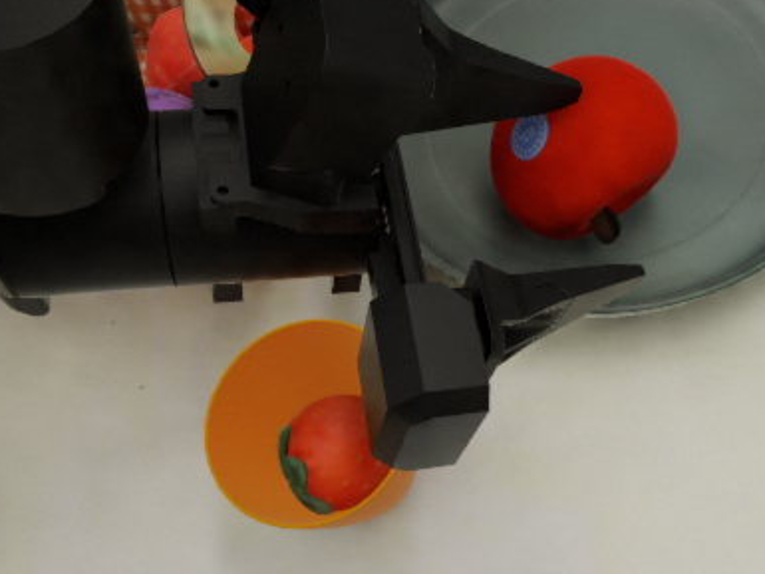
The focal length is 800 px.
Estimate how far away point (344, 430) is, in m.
0.313
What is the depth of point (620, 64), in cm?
32.8
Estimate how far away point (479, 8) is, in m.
0.440
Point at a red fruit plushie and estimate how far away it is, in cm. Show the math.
Position in the image: (557, 169)
Endpoints: (522, 225), (639, 67)
Size in the image = √((639 - 522)² + (225 - 67)²) = 197 px
True size ≈ 8.1 cm
Depth = focal length · true size / size in the image = 800 · 8.1 / 197 = 32.9 cm
